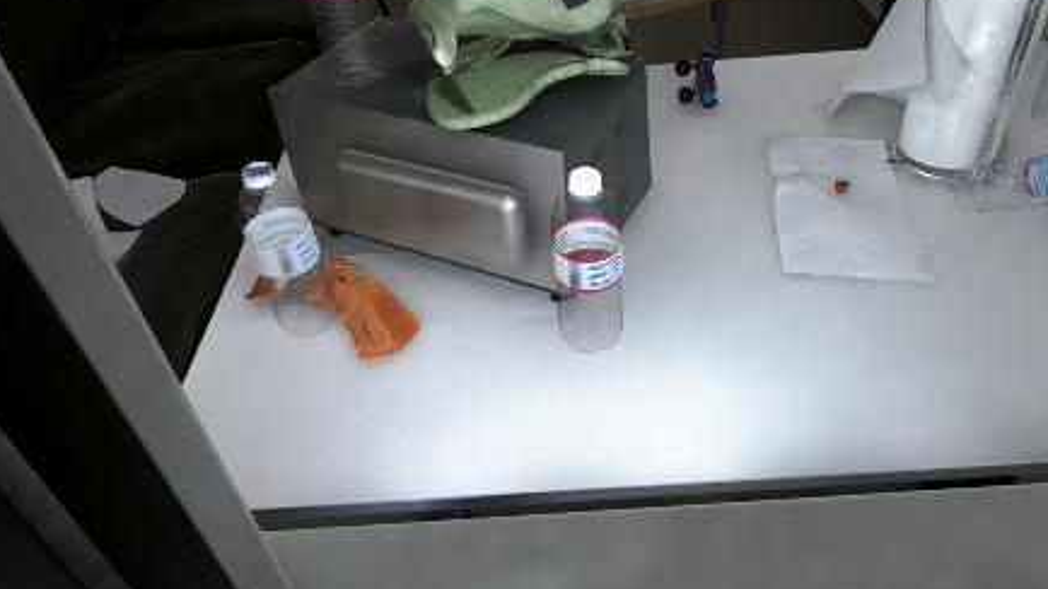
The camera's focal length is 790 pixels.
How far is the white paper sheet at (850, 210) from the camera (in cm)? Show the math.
Physical size ≈ 15.5 cm
Opposite edges: (775, 210), (907, 210)
Size in the image = 907 − 775 = 132 px
Distance from the camera = focal length × physical size ÷ size in the image = 790 × 15.5 ÷ 132 = 92.8 cm
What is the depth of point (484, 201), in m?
0.755
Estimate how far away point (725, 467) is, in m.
0.678
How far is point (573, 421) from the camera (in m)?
0.727
